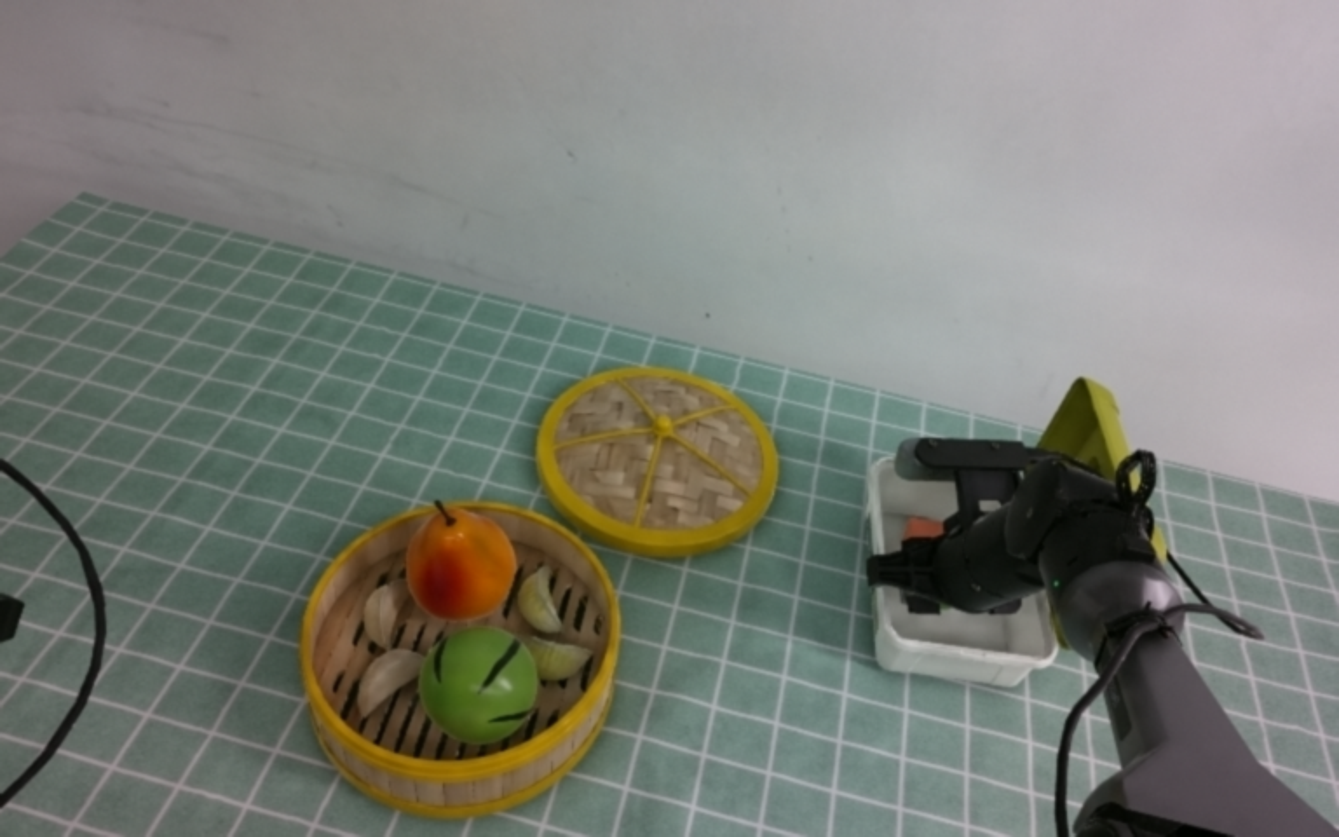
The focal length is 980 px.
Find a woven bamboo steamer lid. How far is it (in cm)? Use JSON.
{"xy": [659, 494], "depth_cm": 83.5}
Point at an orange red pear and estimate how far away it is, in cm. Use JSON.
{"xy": [468, 583], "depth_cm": 68.4}
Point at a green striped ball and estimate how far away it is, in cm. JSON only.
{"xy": [466, 687], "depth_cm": 61.4}
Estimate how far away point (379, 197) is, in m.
1.00
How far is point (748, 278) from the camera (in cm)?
96.4
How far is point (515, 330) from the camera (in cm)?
100.2
